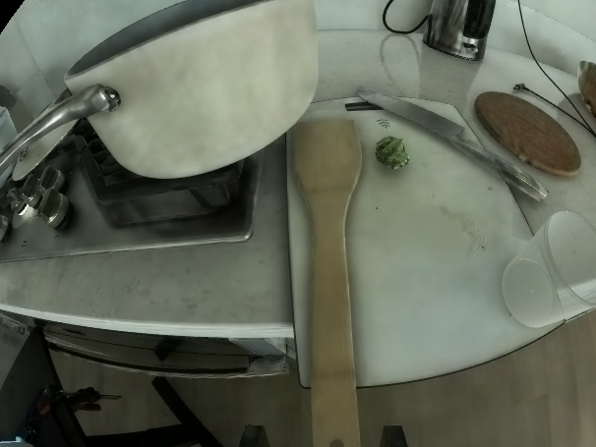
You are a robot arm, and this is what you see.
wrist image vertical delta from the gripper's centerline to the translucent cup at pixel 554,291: Up 4.1 centimetres
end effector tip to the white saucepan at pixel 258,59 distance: 18.3 centimetres
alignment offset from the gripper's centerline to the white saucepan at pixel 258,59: Left 3.7 centimetres, up 16.4 centimetres
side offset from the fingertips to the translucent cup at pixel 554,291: Right 13.1 centimetres
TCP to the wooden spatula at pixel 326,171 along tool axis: 16.7 centimetres
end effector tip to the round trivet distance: 38.8 centimetres
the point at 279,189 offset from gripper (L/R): Left 4.4 centimetres
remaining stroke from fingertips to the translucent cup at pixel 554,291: 4.1 centimetres
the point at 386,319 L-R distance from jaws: Right 3.8 centimetres
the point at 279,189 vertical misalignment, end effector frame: Up 8.5 centimetres
